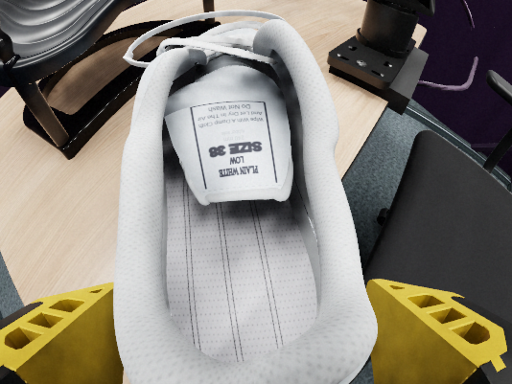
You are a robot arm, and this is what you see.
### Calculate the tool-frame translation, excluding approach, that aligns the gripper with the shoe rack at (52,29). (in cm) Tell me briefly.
Roughly 16.1 centimetres left and 15.1 centimetres up.

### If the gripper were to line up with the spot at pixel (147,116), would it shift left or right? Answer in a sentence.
I'd say left.

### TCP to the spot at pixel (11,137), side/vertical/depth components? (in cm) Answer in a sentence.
The fingertips need to go 31.6 centimetres left, 6.4 centimetres up and 17.8 centimetres forward.

